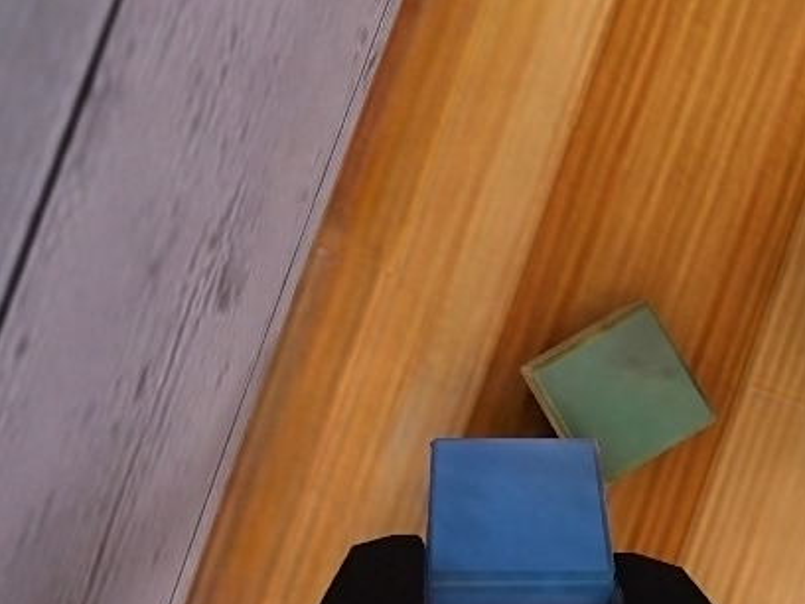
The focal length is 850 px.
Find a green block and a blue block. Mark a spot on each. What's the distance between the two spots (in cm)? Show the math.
Green block: at (622, 358), depth ≈ 17.6 cm
Blue block: at (502, 520), depth ≈ 13.7 cm
Gap across the image ≈ 3.7 cm
Depth gap = 17.6 - 13.7 = 3.9 cm
Distance = √(gap across the image² + depth gap²) = √(3.7² + 3.9²) = 5.4 cm
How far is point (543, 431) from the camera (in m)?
0.20
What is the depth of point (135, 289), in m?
0.11
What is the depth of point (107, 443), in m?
0.12
